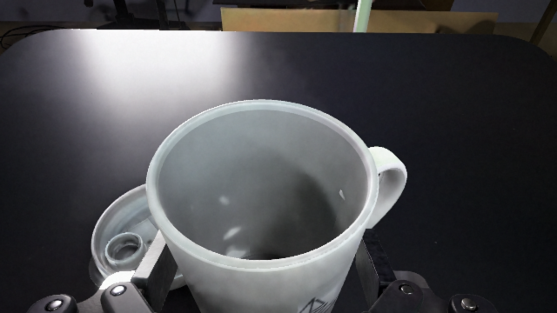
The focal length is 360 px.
[request] Can you tell how far the white mug located at 251,242 is from the camera? (in centimetres) Roughly is fine. Leave out the unit.
[reply] 23
[request] what is distance of point 11,136 to the camera
(in centimetres) Roughly is fine. Leave out the unit.
[reply] 33
[request] I'm trying to tell which is farther from the camera, point 204,283 or point 446,69.
[reply] point 446,69
[request] what depth is point 383,214 at
(in centimetres) Roughly is fine. Leave out the unit.
[reply] 20
[request] Depth estimate for point 144,123, please. (in centimetres) Roughly is fine. Leave out the unit.
[reply] 35
[request] Tell me the distance from the camera to point 516,175. (in centimetres) Roughly is fine. Leave out the unit.
[reply] 30
[request] How far does the camera sit from point 412,310? (in centimetres) Roughly is fine. Leave out the unit.
[reply] 12
